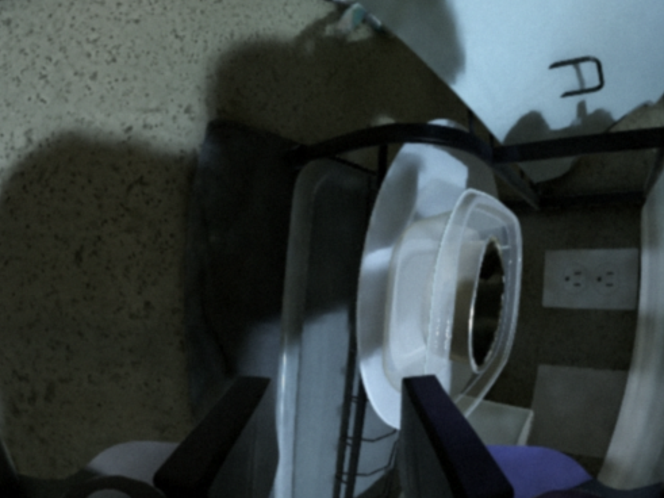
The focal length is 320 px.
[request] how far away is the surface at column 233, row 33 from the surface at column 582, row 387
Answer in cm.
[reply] 50.1
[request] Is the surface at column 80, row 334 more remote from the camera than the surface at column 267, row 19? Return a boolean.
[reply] false
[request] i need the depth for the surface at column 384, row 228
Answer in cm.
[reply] 18.5
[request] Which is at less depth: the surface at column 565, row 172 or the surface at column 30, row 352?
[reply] surface at column 30, row 352
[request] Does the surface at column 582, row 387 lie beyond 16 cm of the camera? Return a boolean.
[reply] true
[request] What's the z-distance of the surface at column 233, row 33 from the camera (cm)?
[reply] 21.9
